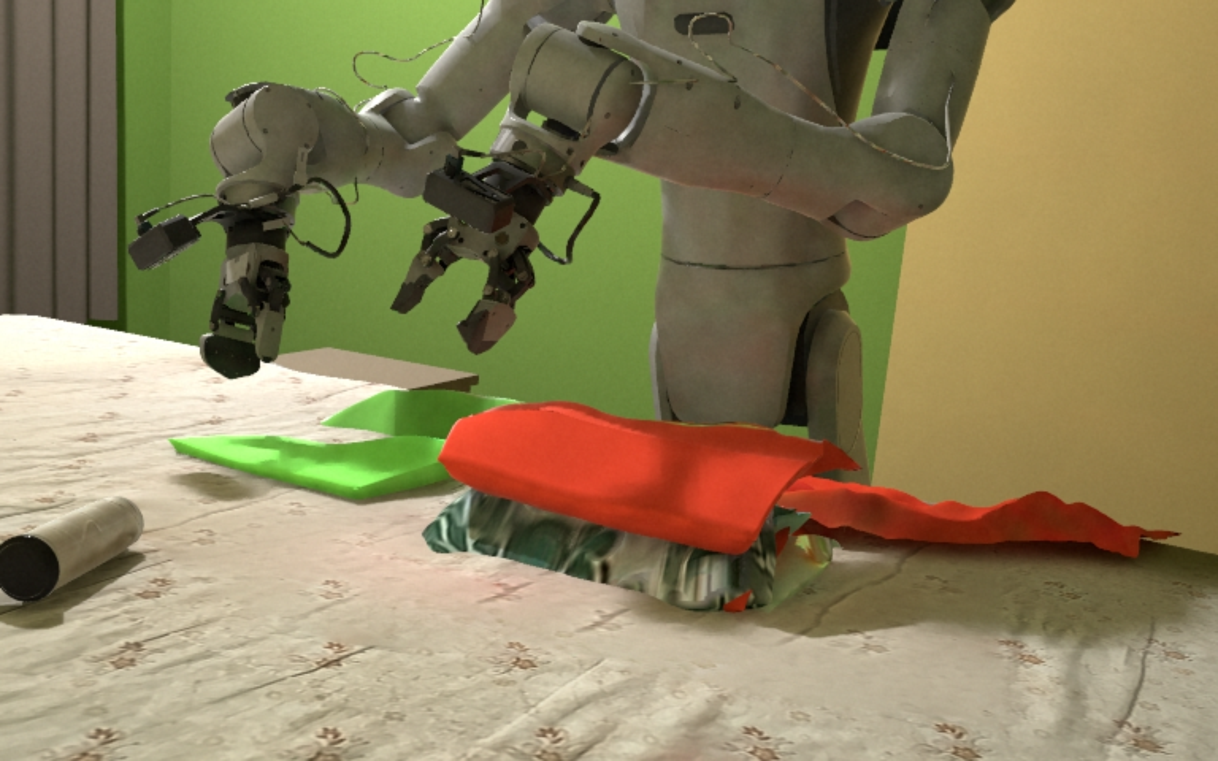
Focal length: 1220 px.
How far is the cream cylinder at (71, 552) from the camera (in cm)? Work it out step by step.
True size ≈ 3.8 cm
Endpoints: (55, 519), (82, 573)
Size in pixels = √((82 − 55)² + (573 − 519)²) = 60 px
Depth = focal length × true size / size in pixels = 1220 × 3.8 / 60 = 77.3 cm
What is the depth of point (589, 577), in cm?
85.9
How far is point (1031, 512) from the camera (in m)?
1.01
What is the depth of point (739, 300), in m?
1.37
